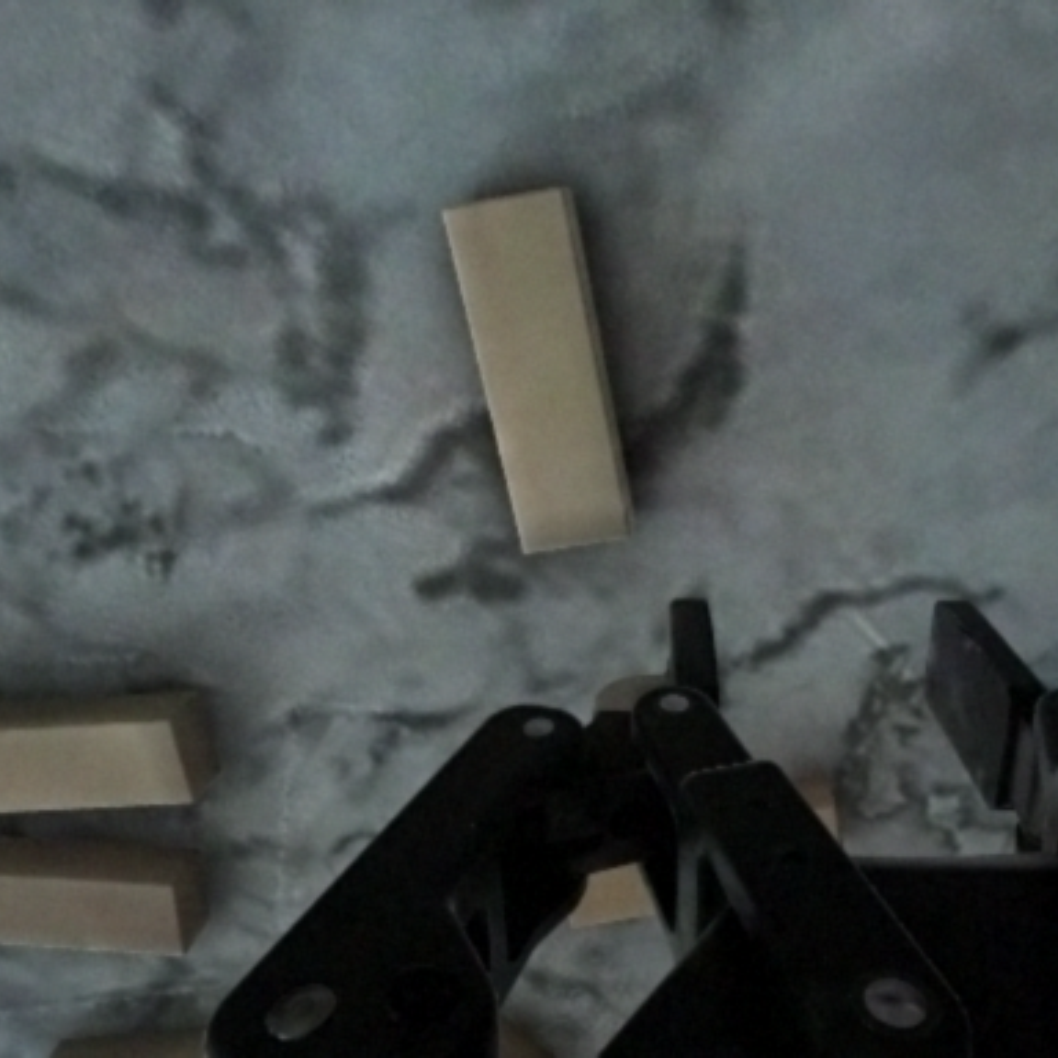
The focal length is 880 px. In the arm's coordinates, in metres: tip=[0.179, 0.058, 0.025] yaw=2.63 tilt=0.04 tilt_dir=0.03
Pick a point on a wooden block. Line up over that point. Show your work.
Wooden block: pixel (108, 910)
Spot straight below the gripper: (790, 556)
Error right in the picture ≈ -0.181 m
Error up in the picture ≈ -0.100 m
Picture right, in the arm's axes = (cos(yaw), sin(yaw)) = (cos(2.63), sin(2.63)) = (-0.872, 0.490)
Picture up, in the arm's axes = (-sin(yaw), cos(yaw)) = (-0.490, -0.872)
Move = error right * picture right + error up * picture up = -0.181 * (-0.872, 0.490) + (-0.100) * (-0.490, -0.872) = (0.207, -0.001) m
New position = tip + move = (0.179, 0.058) + (0.207, -0.001) = (0.386, 0.057) m
Distance to move = sqrt(0.207^2 + (-0.001)^2) = 0.207 m
Lined up before the move (within 0.02 m)? 0.207 >= 0.02, so no
